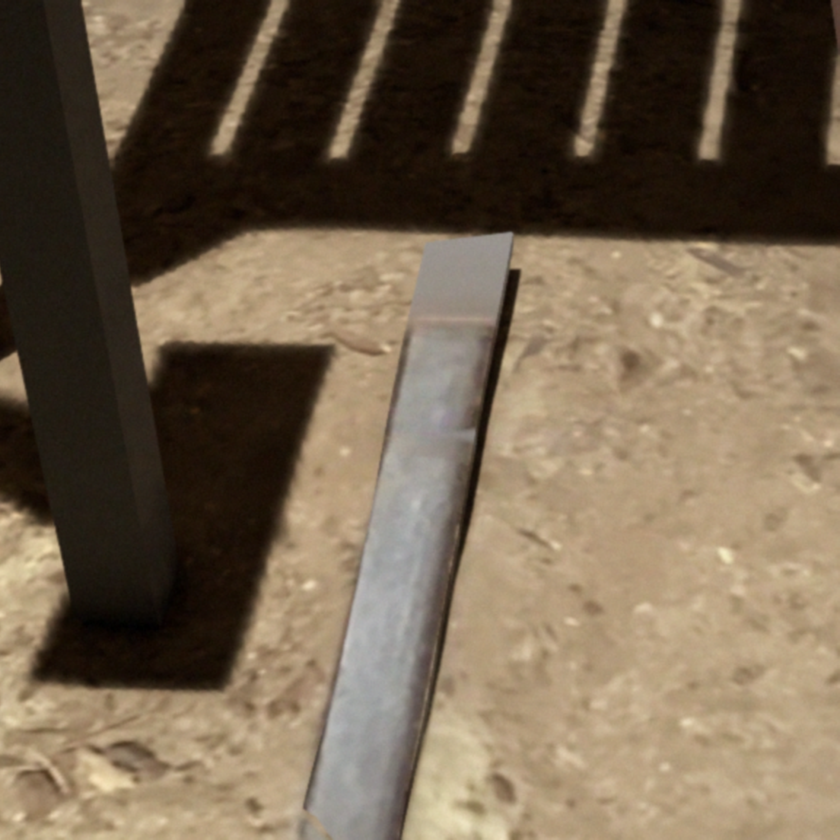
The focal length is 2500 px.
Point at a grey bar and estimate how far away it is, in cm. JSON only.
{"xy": [422, 438], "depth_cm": 124.2}
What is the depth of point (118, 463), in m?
1.124
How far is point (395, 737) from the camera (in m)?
1.093
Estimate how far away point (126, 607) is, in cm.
118.6
